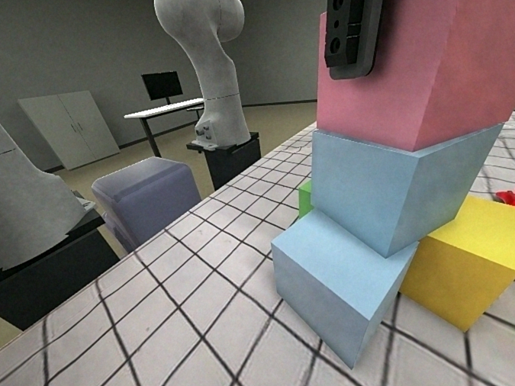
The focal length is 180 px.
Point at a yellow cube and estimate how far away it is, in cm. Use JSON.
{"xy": [452, 290], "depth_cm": 12.6}
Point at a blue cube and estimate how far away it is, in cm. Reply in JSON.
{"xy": [373, 181], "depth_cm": 10.6}
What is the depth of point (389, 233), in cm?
10.7
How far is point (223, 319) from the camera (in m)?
0.163
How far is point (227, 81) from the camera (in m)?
0.498
